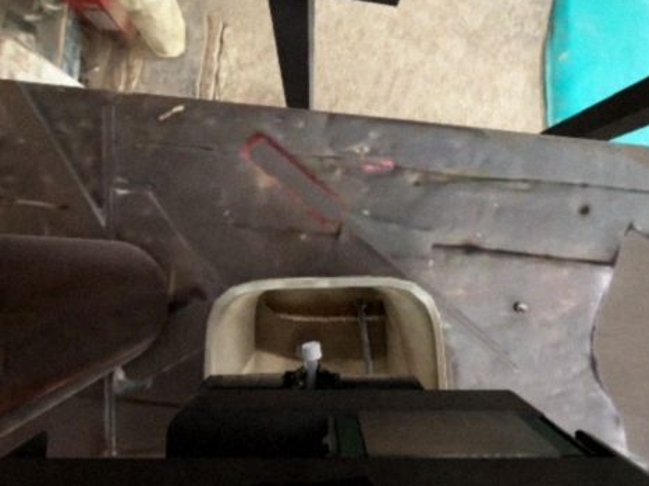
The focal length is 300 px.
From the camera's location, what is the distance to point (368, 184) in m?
0.240

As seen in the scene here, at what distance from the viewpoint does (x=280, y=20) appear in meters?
0.308

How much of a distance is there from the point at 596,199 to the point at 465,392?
0.883 feet

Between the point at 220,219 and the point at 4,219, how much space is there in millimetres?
171

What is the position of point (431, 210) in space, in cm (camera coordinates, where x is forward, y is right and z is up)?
(24.1, 8.4, 2.8)

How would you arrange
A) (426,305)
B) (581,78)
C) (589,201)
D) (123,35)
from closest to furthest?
(426,305)
(589,201)
(123,35)
(581,78)

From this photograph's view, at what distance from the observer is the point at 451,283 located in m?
0.241

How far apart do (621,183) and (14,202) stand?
0.488 metres

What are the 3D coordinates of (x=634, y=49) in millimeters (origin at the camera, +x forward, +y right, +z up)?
(979, 1018, 646)

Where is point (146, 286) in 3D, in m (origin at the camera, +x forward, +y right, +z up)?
(0.202, -0.121, -0.028)

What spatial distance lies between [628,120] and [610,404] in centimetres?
37.5

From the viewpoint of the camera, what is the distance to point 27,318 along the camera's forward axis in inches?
4.52

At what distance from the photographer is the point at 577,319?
0.245 m

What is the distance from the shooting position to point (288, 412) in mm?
58

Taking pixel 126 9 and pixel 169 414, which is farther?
pixel 126 9

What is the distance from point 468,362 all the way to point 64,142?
1.192 feet

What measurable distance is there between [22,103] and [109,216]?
12.3 centimetres

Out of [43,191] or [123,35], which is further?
[123,35]

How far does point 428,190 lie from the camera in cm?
24.2

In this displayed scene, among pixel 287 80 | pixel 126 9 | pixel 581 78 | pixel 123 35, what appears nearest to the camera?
pixel 287 80

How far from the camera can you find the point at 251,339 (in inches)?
8.66

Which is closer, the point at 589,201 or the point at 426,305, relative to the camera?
the point at 426,305

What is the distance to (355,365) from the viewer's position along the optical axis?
232 mm
